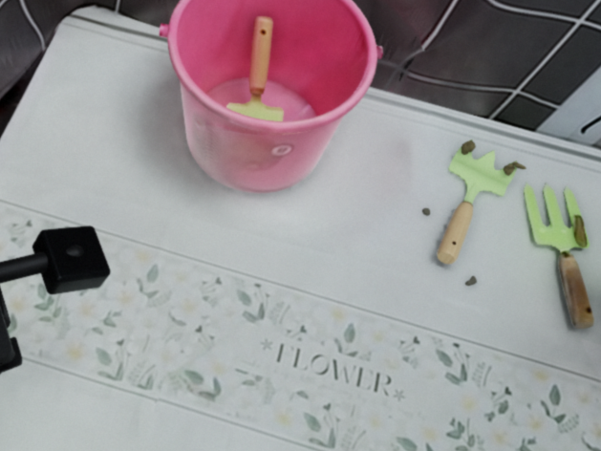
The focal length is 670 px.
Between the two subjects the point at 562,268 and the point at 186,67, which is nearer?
the point at 186,67

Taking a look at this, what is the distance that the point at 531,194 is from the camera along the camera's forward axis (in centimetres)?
81.9

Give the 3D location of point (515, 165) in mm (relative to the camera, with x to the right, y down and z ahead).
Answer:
(246, -70, 799)

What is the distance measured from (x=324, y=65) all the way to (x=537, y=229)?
30.7 centimetres

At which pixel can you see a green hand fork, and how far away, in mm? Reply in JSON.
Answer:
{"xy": [572, 283], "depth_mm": 753}

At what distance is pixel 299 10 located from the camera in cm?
72.6

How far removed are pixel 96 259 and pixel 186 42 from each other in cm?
31.4

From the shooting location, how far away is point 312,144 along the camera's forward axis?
2.211ft

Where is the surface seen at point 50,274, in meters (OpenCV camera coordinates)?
(-0.168, 0.033, 0.435)

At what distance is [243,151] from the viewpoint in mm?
661

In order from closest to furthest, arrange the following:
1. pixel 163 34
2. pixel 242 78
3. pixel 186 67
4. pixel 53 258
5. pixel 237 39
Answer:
1. pixel 53 258
2. pixel 163 34
3. pixel 186 67
4. pixel 237 39
5. pixel 242 78

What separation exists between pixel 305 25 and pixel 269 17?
4.1cm

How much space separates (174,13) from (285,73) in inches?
7.83

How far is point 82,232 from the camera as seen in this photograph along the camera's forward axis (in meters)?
0.46

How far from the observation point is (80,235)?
458 millimetres

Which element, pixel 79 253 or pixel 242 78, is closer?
pixel 79 253

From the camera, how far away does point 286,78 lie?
81.2 cm

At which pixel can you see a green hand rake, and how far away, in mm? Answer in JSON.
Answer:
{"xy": [484, 172], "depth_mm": 819}

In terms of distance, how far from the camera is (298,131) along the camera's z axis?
2.001 ft
